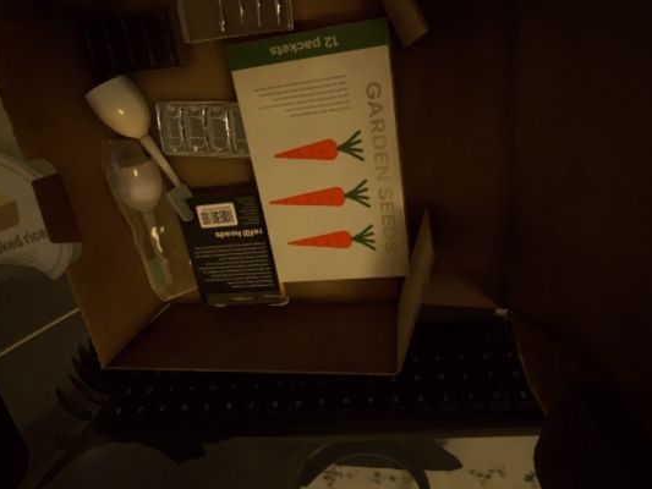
Measured point to point, the dark blade dispenser seen at 109,51 and the white box seen at 326,224 are 21.5 centimetres apart.
The picture puts the dark blade dispenser seen at 109,51 at a depth of 34.7 centimetres.
In this photo, of the spot at pixel 43,39 and the spot at pixel 604,61, the more distant one is the spot at pixel 43,39.
In this image, the depth of the white box seen at 326,224 is roughly 35.2 centimetres.
The straight-line distance between the spot at pixel 338,242 and the spot at pixel 43,39 is 25.8 centimetres.
Judging by eye, the spot at pixel 214,226 is 38.4 centimetres from the camera.
The spot at pixel 255,357 and the spot at pixel 231,378 are 4.9 centimetres apart.
From where the picture was taken, the spot at pixel 255,357 is about 35.7 centimetres away.
